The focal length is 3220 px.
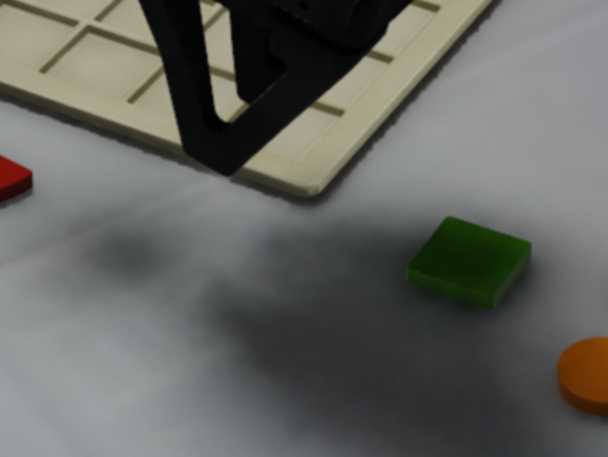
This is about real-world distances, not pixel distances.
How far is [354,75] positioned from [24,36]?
0.321 ft

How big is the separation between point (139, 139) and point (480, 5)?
0.12 m

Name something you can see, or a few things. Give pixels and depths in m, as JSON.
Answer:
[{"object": "green tile", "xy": [467, 271], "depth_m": 0.855}]

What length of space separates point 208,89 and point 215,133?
0.01 meters

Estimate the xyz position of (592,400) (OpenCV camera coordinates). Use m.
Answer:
(0.073, 0.044, 0.815)

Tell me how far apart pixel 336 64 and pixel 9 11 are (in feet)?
0.68

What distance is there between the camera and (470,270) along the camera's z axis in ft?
2.81

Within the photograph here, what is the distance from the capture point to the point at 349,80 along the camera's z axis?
0.93 metres

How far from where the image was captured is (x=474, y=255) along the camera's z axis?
33.86 inches

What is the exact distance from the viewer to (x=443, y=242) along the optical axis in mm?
864

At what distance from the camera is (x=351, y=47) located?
0.77m

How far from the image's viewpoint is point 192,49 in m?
0.81

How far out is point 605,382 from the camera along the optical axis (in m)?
0.82

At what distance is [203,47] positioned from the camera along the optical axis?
816 mm

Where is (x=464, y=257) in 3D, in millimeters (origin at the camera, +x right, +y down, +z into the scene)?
(43, 8, 860)
